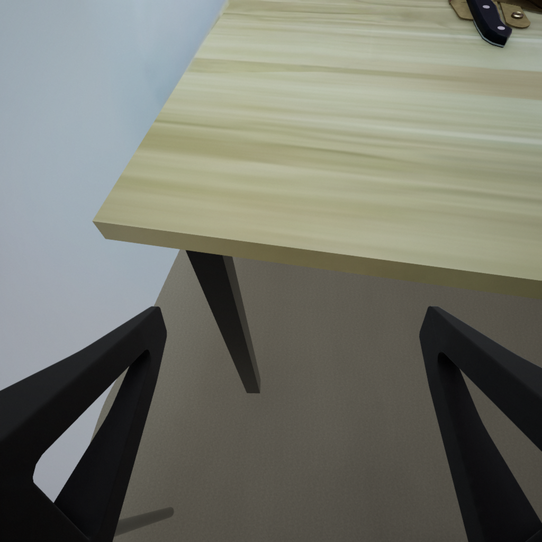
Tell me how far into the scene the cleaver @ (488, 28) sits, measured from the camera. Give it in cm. It's roughly 36.2cm from the lens.
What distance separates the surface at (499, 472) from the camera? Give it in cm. Close to 8.7cm.
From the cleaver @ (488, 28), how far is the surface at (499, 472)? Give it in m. I get 0.447m.
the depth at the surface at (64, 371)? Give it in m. About 0.076m from the camera.
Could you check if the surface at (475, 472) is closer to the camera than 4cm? no
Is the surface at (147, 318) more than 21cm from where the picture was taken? no
